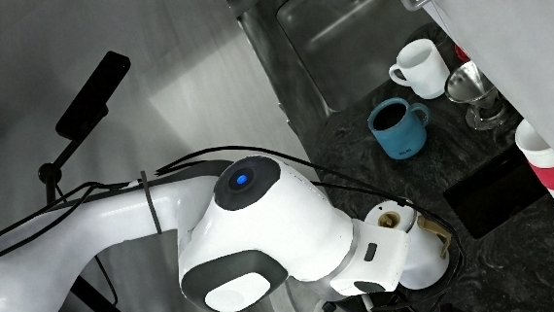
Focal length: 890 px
the blue mug at (398, 119) real width ... 0.11 metres
